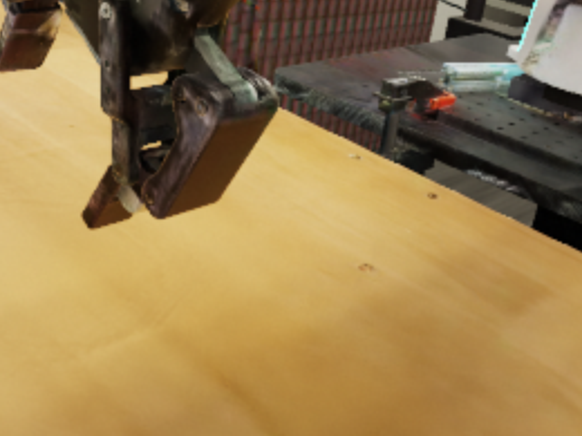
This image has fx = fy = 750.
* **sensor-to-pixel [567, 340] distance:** 418 mm
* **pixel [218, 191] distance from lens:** 267 mm
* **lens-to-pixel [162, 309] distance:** 395 mm
